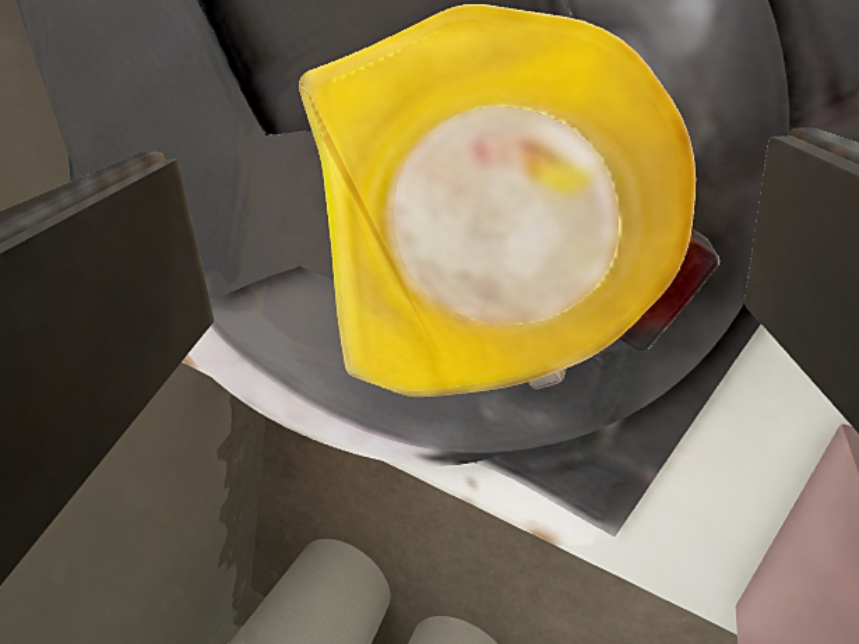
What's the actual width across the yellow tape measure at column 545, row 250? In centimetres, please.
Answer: Looks like 7.9 cm.
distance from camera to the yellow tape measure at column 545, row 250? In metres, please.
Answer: About 0.126 m from the camera.
